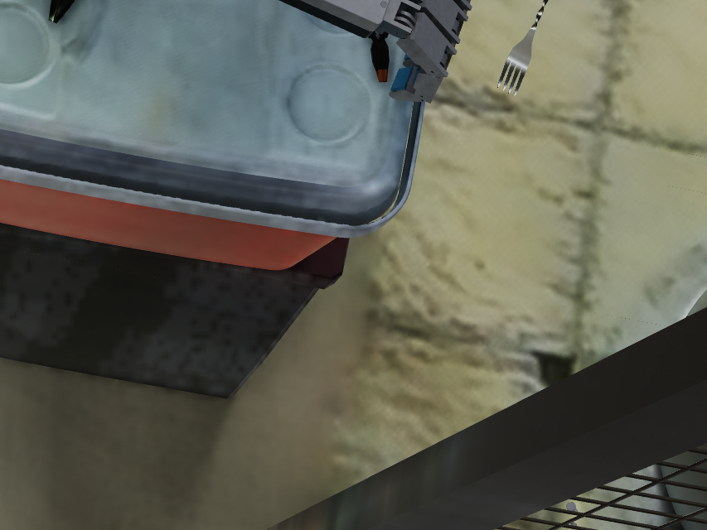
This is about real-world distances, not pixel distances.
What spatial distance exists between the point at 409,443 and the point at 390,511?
1564mm

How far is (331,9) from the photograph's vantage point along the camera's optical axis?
8.235 feet

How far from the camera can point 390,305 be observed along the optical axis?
3.681m

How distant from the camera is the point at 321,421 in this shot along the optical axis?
3.634 meters

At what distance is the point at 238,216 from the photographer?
2.660m

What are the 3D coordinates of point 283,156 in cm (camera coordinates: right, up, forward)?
(-6.1, 9.4, 264.4)

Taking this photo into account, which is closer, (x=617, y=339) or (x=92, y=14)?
(x=92, y=14)

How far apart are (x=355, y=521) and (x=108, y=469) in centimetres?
141.5

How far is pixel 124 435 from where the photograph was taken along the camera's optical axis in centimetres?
358.1

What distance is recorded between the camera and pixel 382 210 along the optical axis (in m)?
2.703

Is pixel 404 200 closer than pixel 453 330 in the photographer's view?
Yes

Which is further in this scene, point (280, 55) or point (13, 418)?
point (13, 418)

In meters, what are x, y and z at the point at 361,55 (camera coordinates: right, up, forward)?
(0.007, 0.184, 2.678)

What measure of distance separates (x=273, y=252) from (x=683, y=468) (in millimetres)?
1045

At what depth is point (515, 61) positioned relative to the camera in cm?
257.0

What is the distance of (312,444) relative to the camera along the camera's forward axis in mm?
3626

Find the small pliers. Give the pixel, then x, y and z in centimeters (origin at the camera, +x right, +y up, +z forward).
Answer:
(378, 55), at (2.2, 18.5, 267.4)

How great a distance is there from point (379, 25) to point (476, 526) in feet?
1.943
